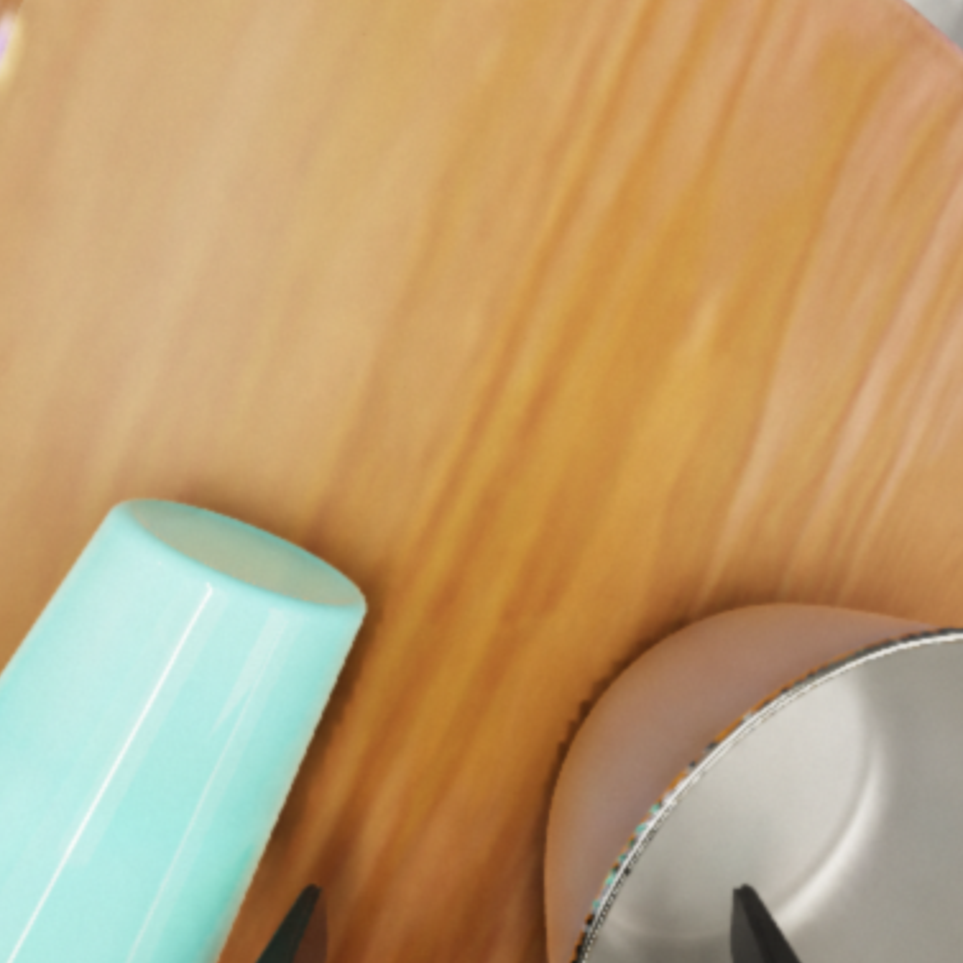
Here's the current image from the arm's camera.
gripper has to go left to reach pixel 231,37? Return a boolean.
True
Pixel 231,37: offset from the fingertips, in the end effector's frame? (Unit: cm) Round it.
You'd move 5 centimetres left, 14 centimetres up and 3 centimetres forward.
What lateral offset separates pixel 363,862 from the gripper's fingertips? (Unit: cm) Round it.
That's 3 centimetres left.
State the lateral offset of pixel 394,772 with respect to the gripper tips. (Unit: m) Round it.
That's 0.03 metres left.
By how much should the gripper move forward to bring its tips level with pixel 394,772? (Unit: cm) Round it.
Approx. 3 centimetres.
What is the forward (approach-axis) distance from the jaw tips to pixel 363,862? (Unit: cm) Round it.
3 centimetres forward.
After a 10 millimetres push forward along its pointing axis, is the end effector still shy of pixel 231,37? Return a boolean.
True
